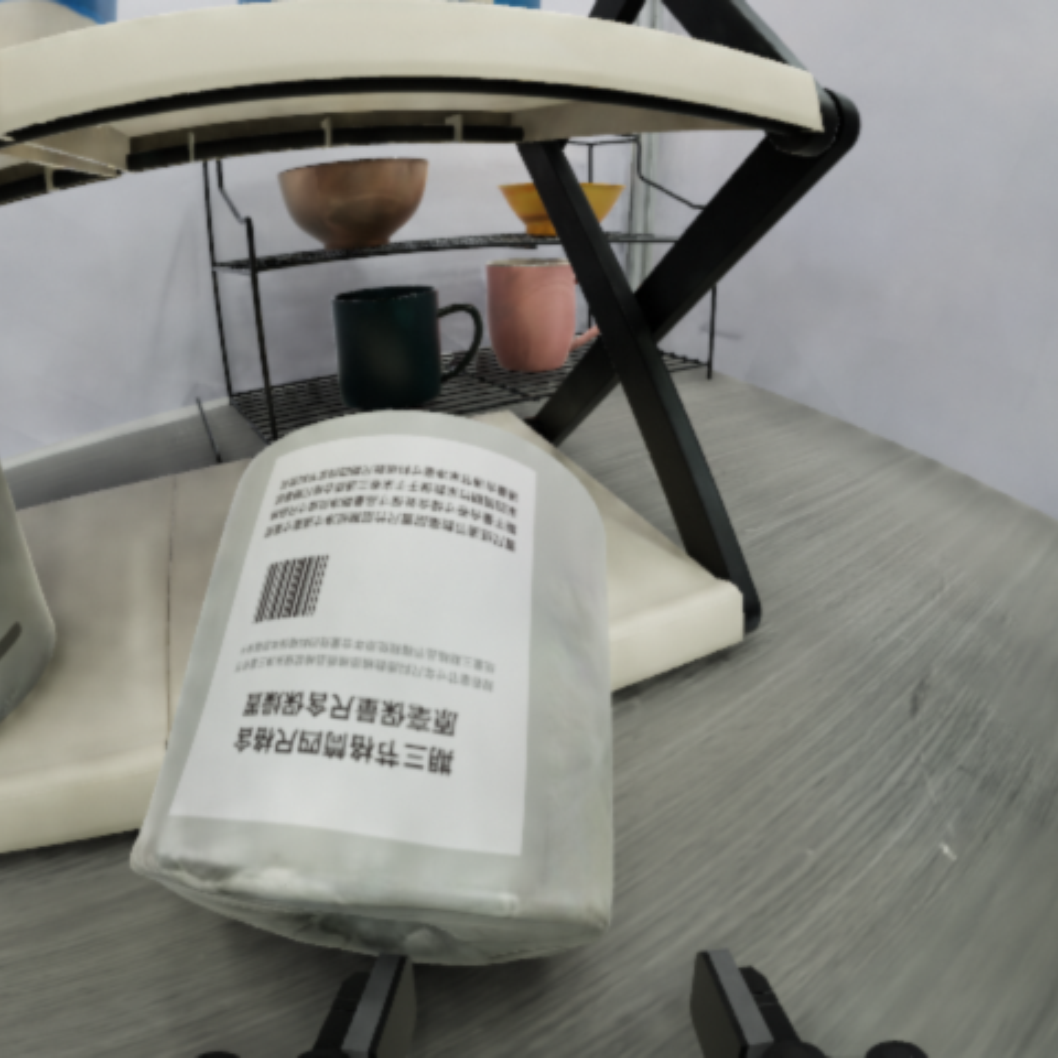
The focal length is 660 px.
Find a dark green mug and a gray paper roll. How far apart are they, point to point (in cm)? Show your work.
Dark green mug: pixel (375, 358), depth ~ 47.2 cm
Gray paper roll: pixel (364, 807), depth ~ 9.5 cm
Offset across the image ~ 19.6 cm
Depth offset = 47.2 - 9.5 = 37.7 cm
Straight-line distance = sqrt(offset across the image**2 + depth offset**2) = sqrt(19.6**2 + 37.7**2) = 42.5 cm
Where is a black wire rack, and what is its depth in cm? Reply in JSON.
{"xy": [252, 263], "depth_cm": 35.9}
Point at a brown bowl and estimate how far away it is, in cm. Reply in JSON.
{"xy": [393, 184], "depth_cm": 44.0}
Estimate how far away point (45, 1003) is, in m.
0.122
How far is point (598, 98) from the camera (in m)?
0.153
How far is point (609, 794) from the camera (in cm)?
13.5
